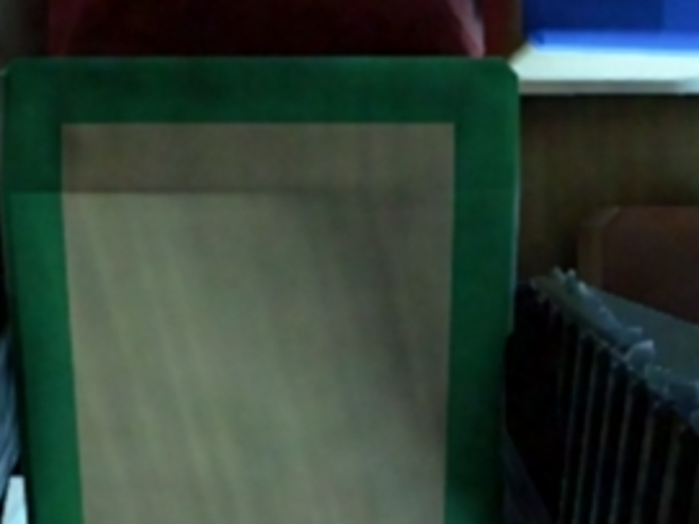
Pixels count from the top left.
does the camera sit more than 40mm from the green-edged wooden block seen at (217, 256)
yes
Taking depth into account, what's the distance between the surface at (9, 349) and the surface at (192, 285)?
13mm
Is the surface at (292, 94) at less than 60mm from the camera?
no
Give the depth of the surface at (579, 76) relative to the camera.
96mm
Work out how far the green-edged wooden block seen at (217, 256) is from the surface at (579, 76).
33mm
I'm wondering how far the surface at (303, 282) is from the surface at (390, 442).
12mm
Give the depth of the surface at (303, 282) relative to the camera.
80mm
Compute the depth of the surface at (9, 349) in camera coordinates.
83mm
